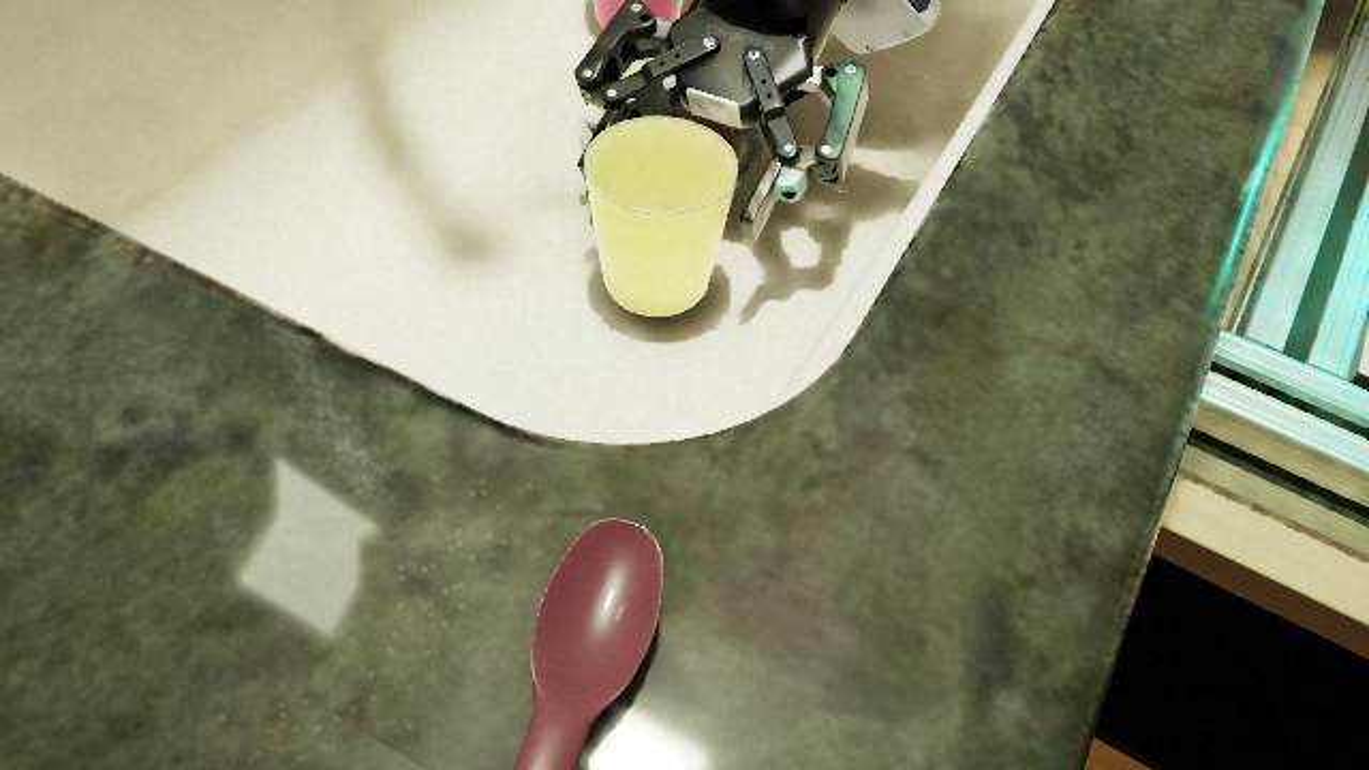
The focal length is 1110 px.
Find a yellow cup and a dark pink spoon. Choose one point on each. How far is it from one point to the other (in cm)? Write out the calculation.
Yellow cup: pixel (679, 163), depth ≈ 59.0 cm
Dark pink spoon: pixel (574, 636), depth ≈ 24.3 cm
Difference across the image ≈ 17.5 cm
Depth difference = 59.0 - 24.3 = 34.7 cm
Distance = sqrt(difference across the image^2 + depth difference^2) = sqrt(17.5^2 + 34.7^2) = 38.9 cm
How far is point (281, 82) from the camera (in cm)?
60.8
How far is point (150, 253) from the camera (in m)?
0.311
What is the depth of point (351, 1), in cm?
63.3
